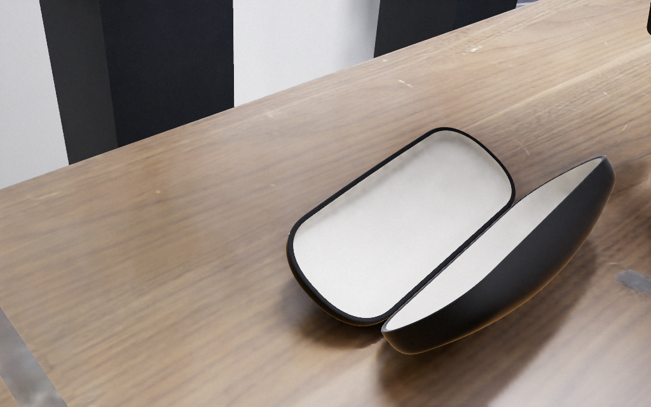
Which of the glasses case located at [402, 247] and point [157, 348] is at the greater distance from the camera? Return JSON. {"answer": "glasses case located at [402, 247]"}
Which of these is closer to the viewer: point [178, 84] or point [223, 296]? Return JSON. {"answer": "point [223, 296]"}
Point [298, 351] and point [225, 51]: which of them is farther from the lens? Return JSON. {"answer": "point [225, 51]"}
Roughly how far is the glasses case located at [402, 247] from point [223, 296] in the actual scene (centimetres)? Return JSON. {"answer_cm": 9.6}
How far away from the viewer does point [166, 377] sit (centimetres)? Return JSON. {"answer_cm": 32.1}
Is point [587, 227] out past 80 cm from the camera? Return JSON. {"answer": false}
